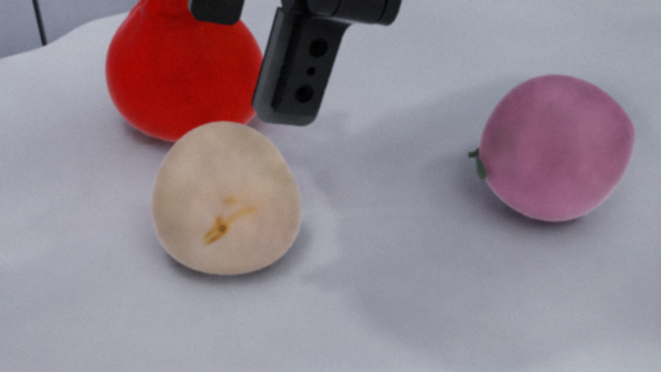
In this image, the depth of the spot at (14, 228) is roughly 337 mm.
In this image, the depth of the pink peach @ (535, 127) is roughly 321 mm.
In this image, the depth of the spot at (494, 268) is roughly 317 mm.
In this image, the depth of the spot at (503, 34) is roughly 522 mm.
